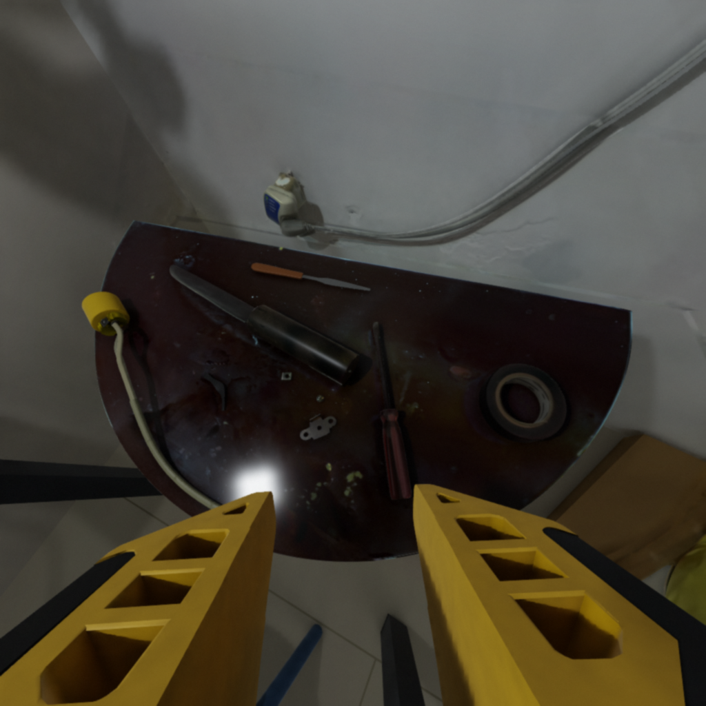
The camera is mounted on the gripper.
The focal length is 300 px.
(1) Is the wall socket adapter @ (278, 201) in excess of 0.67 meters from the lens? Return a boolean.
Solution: False
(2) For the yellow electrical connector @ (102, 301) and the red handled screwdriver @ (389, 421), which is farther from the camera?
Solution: The yellow electrical connector.
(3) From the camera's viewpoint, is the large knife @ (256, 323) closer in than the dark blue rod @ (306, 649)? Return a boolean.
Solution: True
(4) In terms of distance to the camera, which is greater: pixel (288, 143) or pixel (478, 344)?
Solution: Pixel (288, 143).
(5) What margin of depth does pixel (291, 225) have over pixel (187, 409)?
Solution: 0.240 meters.
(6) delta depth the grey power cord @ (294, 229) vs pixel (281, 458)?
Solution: 0.267 meters.
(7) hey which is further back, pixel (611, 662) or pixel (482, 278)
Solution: Pixel (482, 278).
